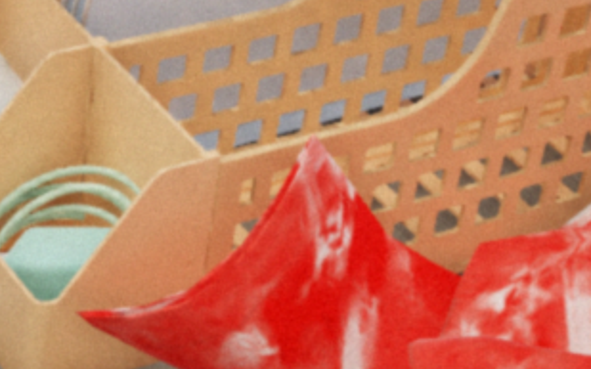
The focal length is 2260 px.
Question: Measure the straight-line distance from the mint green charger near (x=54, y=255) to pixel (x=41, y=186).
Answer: 58 millimetres

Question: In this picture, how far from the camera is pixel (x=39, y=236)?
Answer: 822 millimetres

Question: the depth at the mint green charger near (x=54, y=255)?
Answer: 806 millimetres

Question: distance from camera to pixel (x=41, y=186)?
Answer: 858 millimetres

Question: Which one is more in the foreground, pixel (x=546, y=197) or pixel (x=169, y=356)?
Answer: Pixel (x=169, y=356)

